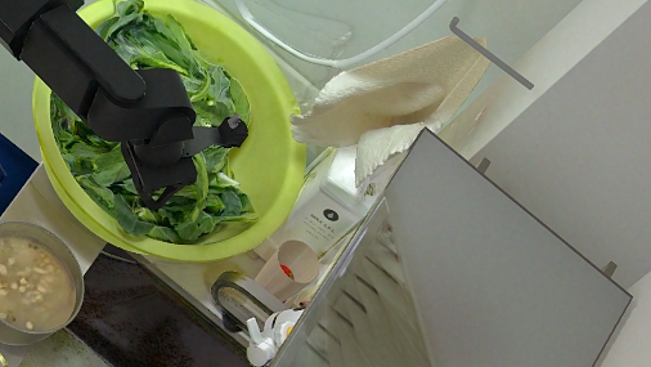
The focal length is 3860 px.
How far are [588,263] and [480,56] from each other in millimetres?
264

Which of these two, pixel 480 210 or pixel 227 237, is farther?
pixel 227 237

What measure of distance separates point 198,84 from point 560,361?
2.061 ft

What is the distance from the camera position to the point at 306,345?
4069 mm

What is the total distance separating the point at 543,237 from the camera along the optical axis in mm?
4296

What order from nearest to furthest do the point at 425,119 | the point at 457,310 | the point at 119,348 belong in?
1. the point at 457,310
2. the point at 425,119
3. the point at 119,348

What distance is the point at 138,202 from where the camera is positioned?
4.57 meters

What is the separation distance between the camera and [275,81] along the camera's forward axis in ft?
15.48

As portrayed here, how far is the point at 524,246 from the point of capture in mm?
4276

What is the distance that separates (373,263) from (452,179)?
165 millimetres

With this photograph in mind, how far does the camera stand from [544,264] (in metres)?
4.28

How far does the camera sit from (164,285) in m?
4.69

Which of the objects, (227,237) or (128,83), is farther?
(227,237)

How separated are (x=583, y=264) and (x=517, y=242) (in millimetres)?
85

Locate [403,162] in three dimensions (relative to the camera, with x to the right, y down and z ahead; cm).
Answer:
(8.6, -2.3, 424.3)

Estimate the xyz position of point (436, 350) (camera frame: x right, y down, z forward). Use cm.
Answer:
(12.0, 18.0, 415.0)

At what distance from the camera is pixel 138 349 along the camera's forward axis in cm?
477.3
